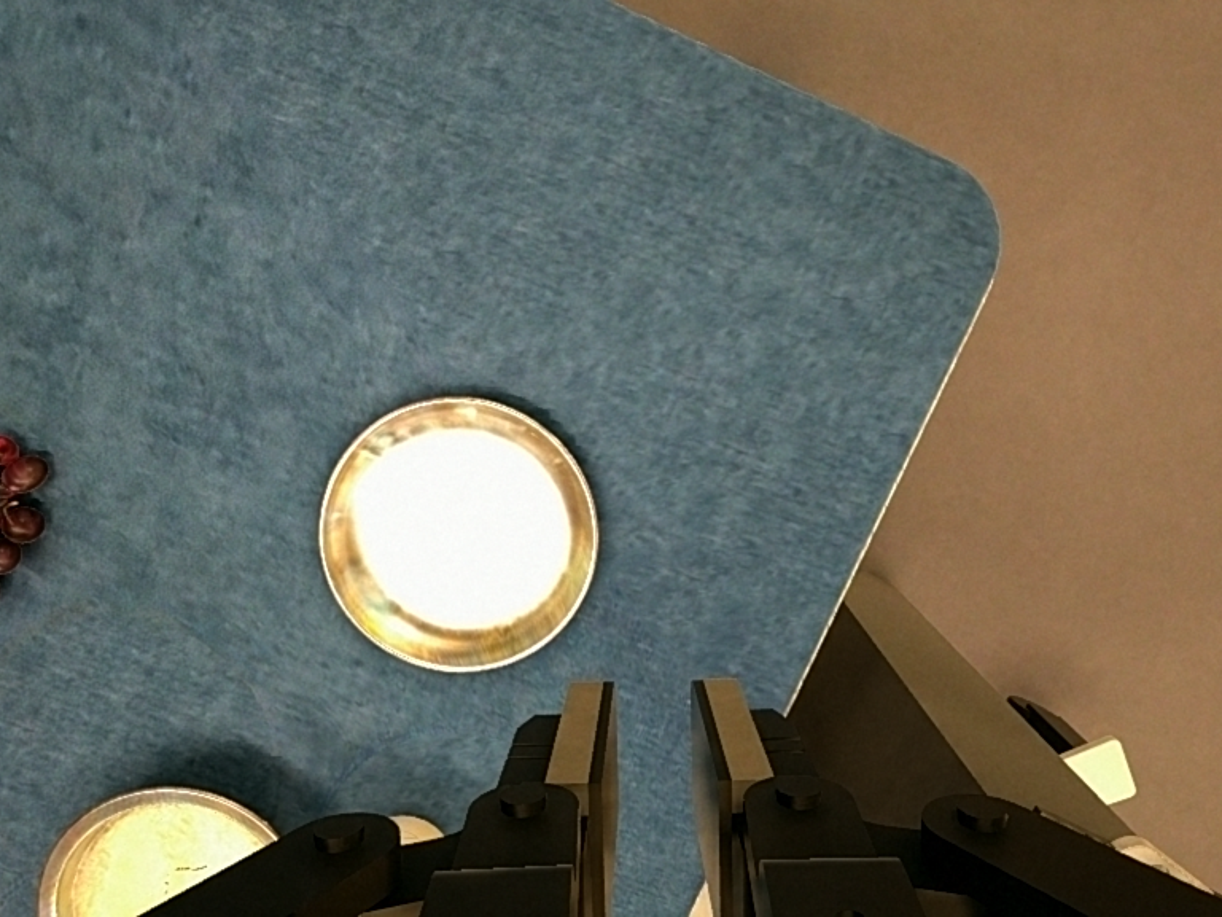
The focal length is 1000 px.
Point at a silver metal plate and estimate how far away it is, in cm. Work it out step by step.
Position in the image: (412, 567)
Edges: (318, 534), (598, 534)
Size in the image = 598 - 318 = 280 px
Real size ≈ 13.9 cm
Depth = focal length × real size / size in the image = 1000 × 13.9 / 280 = 49.6 cm
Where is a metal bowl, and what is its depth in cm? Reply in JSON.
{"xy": [59, 892], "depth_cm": 50.0}
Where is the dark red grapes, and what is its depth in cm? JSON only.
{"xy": [18, 524], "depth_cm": 49.2}
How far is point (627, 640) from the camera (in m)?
0.53
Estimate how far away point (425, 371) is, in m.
0.50
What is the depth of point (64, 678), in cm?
52.1
